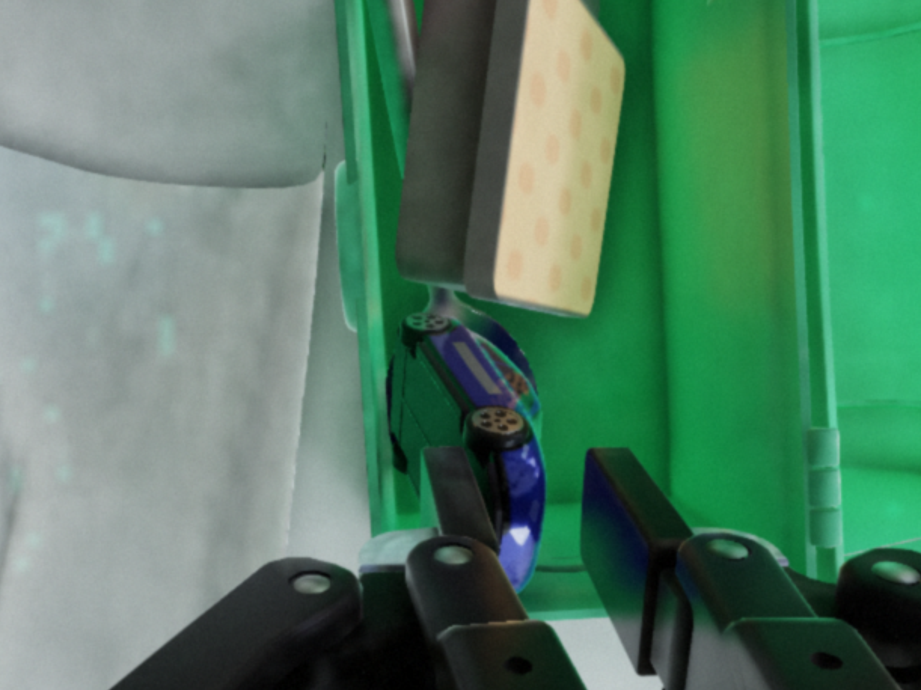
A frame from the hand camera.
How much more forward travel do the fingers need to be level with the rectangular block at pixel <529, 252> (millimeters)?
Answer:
That'd be 23mm.
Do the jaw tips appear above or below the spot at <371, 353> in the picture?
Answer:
The jaw tips appear below the spot at <371, 353> in the picture.
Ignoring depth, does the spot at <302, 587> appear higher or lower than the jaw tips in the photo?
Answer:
In the photo, the spot at <302, 587> appears lower than the jaw tips.
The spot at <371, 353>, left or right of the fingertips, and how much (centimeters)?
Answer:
Looks like 2.6cm left.
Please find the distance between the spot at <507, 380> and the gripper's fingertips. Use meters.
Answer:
It measures 0.027m.
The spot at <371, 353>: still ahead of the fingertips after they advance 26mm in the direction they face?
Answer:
No.
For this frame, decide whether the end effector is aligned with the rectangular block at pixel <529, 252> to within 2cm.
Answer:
No.
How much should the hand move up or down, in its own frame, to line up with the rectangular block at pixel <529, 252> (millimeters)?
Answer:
It's 39mm up.
